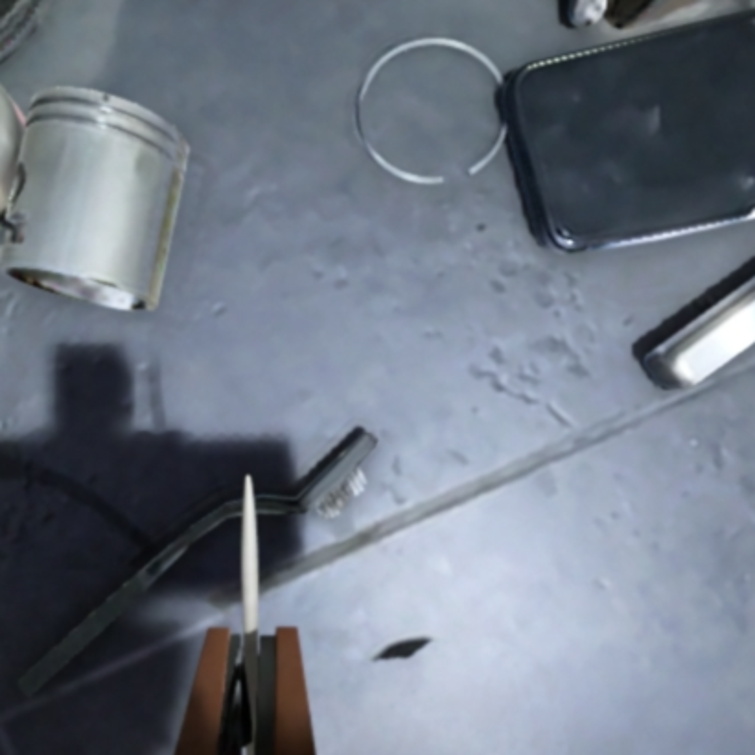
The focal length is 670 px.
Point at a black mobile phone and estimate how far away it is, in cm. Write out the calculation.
Location: (754, 105)
Edge pixels: (683, 24), (731, 222)
Span in pixels = sqrt((731 - 683)^2 + (222 - 24)^2) = 204 px
Actual span: about 8.2 cm
Distance from the camera = focal length * actual span / span in pixels = 670 * 8.2 / 204 = 26.9 cm
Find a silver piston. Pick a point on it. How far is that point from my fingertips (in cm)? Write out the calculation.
Where the fingertips would meet: at (253, 684), depth: about 13.4 cm
Silver piston: at (72, 186), depth: about 21.7 cm
Ahead = object depth - fingertip depth = 21.7 - 13.4 = 8.3 cm
Right of the fingertips: about -6.2 cm
Down from the fingertips: about -12.7 cm
Total distance = sqrt(ahead^2 + right^2 + down^2) = sqrt(8.3^2 + (-6.2)^2 + (-12.7)^2) = 16.4 cm
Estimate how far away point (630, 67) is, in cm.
26.7
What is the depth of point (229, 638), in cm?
12.7
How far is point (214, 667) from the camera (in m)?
0.119
